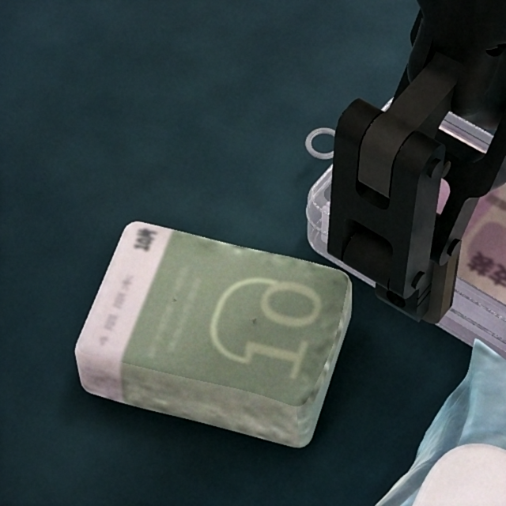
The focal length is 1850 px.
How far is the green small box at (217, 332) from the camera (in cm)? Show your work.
True size: about 7.4 cm
Endpoints: (94, 301), (335, 363)
Size in pixels = sqrt((335 - 94)^2 + (363 - 301)^2) = 249 px
Distance from the camera = focal length * true size / size in pixels = 1850 * 7.4 / 249 = 55.0 cm
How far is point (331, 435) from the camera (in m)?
0.549
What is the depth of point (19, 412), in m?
0.555
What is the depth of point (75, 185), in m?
0.602
